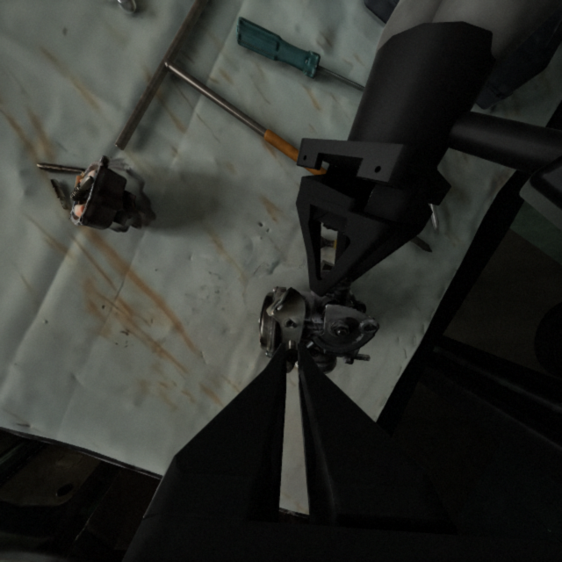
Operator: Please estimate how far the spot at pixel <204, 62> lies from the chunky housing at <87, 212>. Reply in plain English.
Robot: The distance separating the spot at pixel <204, 62> and the chunky housing at <87, 212> is roughly 19.5 cm.
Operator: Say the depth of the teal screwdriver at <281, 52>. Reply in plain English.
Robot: Measured from the camera, the teal screwdriver at <281, 52> is 17.7 cm away.
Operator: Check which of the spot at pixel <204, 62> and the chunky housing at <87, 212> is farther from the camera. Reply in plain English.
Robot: Looking at the spot at pixel <204, 62> and the chunky housing at <87, 212>, the one further back is the spot at pixel <204, 62>.
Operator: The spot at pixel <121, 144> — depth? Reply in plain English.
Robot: The distance from the camera to the spot at pixel <121, 144> is 17.2 cm.
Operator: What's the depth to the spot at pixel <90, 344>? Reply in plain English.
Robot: Along the camera's viewing axis, the spot at pixel <90, 344> is 19.4 cm out.
